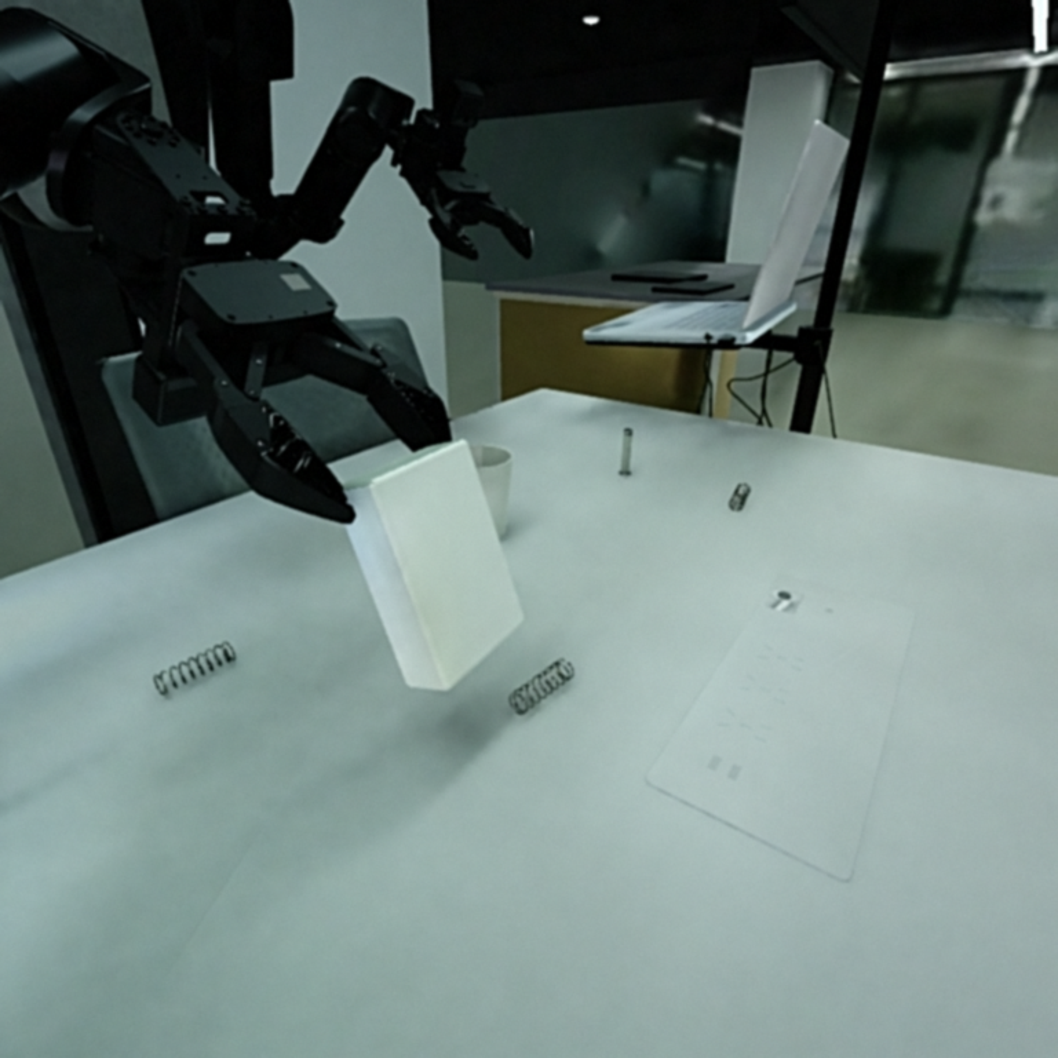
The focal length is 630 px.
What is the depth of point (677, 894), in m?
0.302
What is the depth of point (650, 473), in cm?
80.1
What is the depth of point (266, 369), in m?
0.378
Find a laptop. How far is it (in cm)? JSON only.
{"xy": [729, 325], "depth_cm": 91.3}
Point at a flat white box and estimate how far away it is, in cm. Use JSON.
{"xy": [441, 554], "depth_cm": 34.9}
